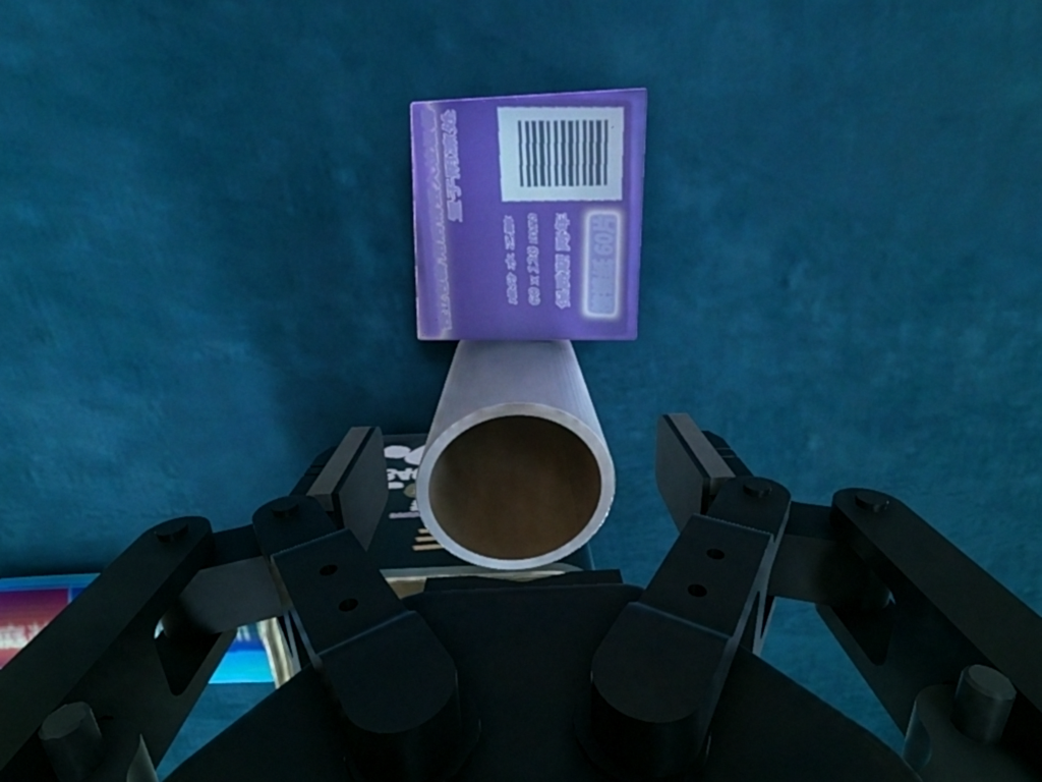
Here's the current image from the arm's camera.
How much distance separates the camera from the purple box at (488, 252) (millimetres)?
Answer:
162 mm
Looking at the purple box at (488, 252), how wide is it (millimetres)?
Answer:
64 mm
